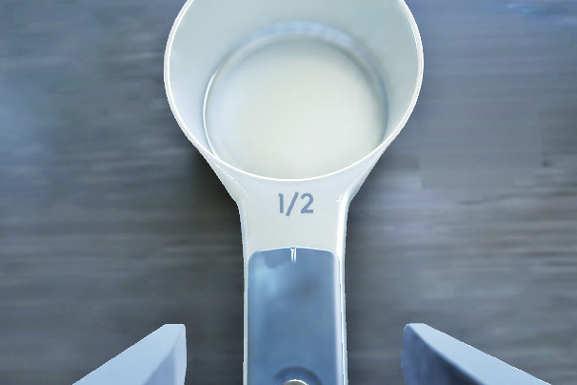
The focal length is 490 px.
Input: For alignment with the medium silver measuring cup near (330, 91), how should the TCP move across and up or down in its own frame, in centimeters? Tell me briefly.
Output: You'd move 1.9 cm right and 5.2 cm up.
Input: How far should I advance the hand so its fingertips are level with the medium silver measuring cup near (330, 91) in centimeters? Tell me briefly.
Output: Roughly 8.2 cm ahead of the tips.
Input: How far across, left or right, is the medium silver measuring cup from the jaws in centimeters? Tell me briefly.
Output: Approximately 1.9 cm right.
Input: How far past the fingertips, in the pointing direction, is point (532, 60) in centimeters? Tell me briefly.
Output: I'd say 8.2 cm.
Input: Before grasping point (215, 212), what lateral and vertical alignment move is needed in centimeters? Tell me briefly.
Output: Roughly 2.2 cm left and 1.2 cm up.
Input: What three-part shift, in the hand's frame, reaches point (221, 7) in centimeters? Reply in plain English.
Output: 1.8 cm left, 7.8 cm up and 7.6 cm forward to reach point (221, 7).
